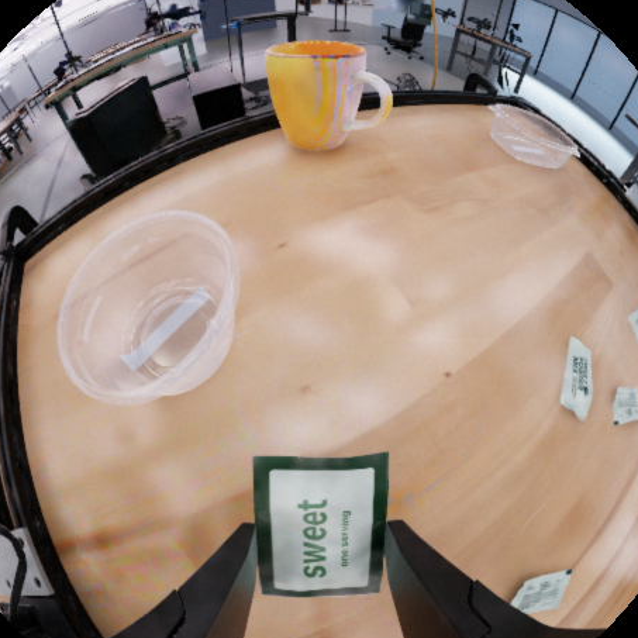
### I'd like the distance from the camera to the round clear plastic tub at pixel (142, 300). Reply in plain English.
Its depth is about 172 mm.

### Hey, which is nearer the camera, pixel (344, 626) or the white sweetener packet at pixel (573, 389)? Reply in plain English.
Pixel (344, 626), I think.

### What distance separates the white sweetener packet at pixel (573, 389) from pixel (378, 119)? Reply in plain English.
~263 mm

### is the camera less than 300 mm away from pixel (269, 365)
Yep.

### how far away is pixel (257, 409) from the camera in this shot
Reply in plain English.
About 149 mm.

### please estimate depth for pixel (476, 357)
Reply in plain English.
163 mm from the camera.

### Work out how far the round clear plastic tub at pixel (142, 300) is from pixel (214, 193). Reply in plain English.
Estimated: 115 mm.

